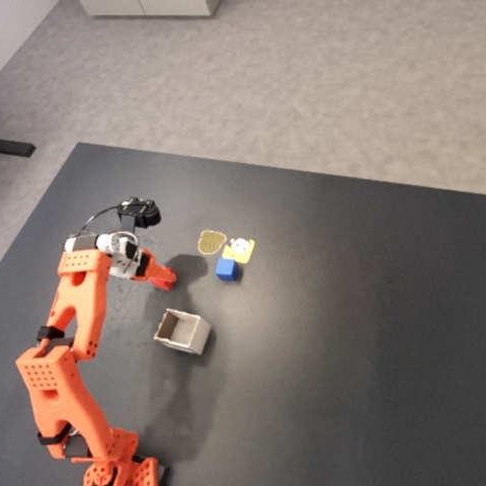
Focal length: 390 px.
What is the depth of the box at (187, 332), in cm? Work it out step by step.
Real span: about 7.7 cm
Edges: (159, 325), (207, 337)
Span in pixels = sqrt((207 - 159)^2 + (337 - 325)^2) = 49 px
Depth = focal length * real span / span in pixels = 390 * 7.7 / 49 = 61.3 cm
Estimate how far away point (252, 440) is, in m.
0.546
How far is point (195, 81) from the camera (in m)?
2.099
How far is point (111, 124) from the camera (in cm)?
207.0
